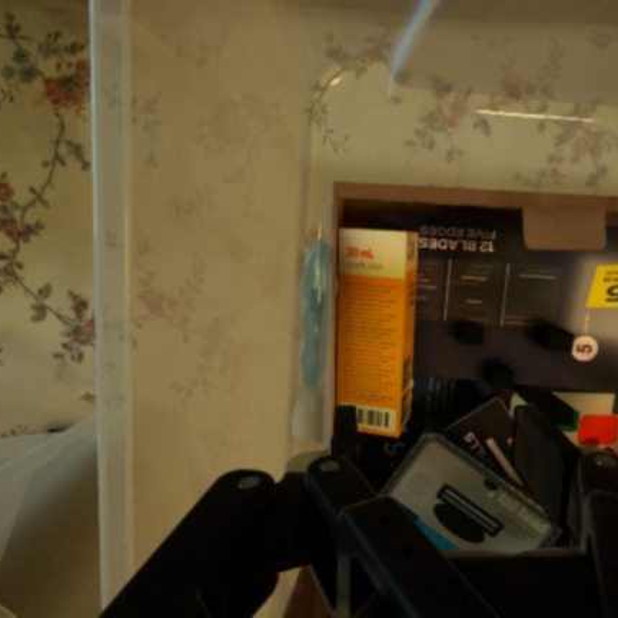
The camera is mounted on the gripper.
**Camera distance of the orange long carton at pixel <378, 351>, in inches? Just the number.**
12.1

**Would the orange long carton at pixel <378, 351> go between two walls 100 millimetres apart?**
Yep

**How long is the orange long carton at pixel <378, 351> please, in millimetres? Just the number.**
132

